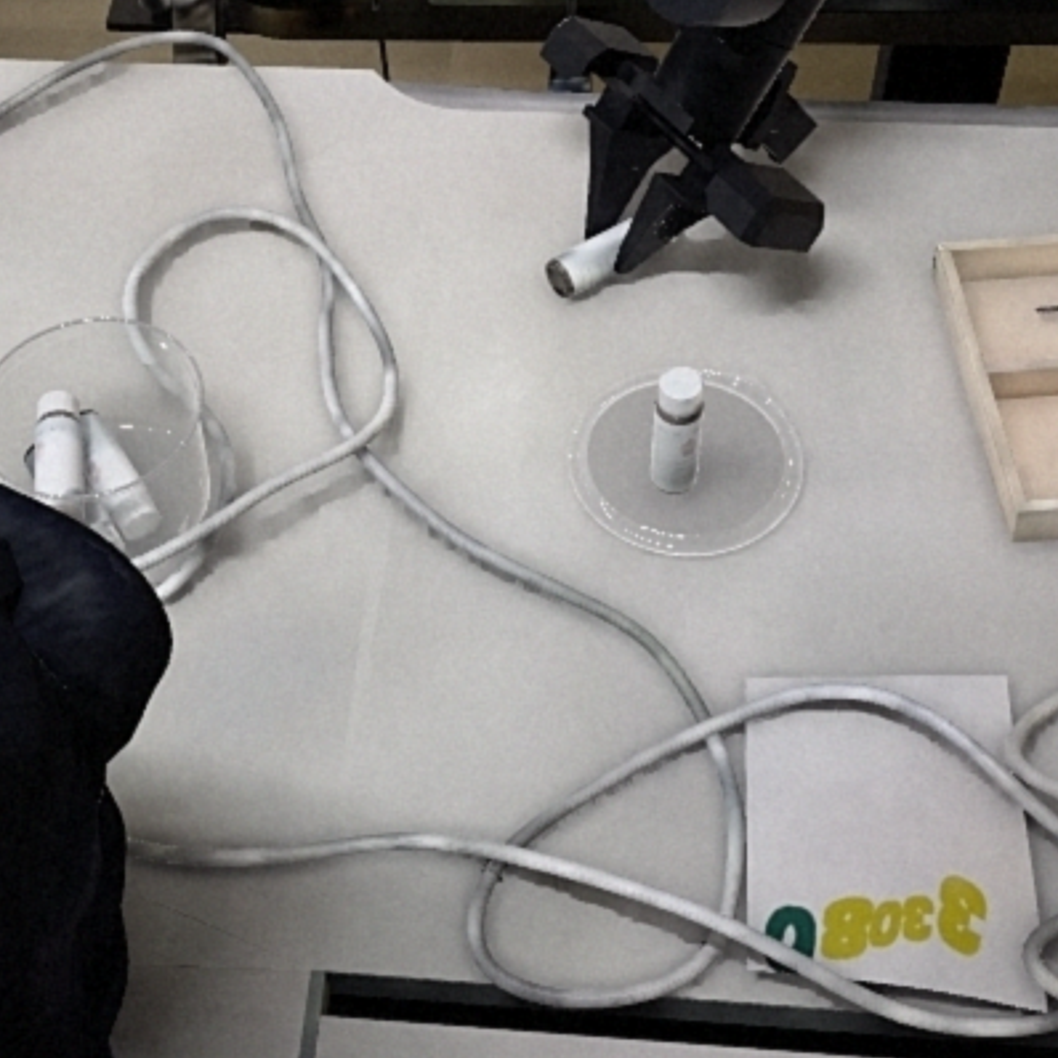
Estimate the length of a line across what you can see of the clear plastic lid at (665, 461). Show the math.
Actual size ≈ 12.2 cm
Edge pixels: (566, 461), (802, 461)
Size in pixels = 802 − 566 = 236 px
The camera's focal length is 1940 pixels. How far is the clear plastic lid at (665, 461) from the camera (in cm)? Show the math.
Distance = focal length × actual size / size in pixels = 1940 × 12.2 / 236 = 100.3 cm
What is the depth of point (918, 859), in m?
0.844
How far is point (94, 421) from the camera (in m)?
1.015
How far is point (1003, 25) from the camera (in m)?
1.218
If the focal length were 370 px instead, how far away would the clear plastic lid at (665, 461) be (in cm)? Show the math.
Distance = focal length × actual size / size in pixels = 370 × 12.2 / 236 = 19.1 cm
